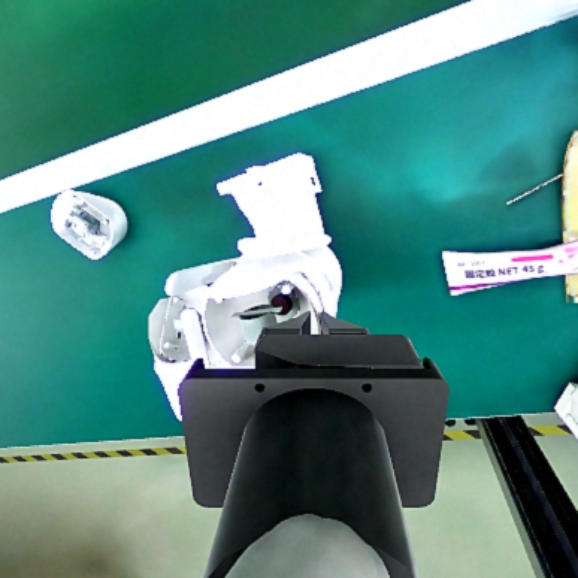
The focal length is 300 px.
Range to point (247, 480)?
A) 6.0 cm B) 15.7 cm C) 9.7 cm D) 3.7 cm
C
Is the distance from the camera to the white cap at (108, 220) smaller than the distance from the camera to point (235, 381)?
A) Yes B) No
B
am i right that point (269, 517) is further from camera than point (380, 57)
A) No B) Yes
A
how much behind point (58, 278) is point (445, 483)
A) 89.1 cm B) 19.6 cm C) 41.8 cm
A
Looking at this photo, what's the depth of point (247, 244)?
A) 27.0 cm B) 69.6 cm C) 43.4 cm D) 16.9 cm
D
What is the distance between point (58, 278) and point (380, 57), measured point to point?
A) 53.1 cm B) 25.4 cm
A
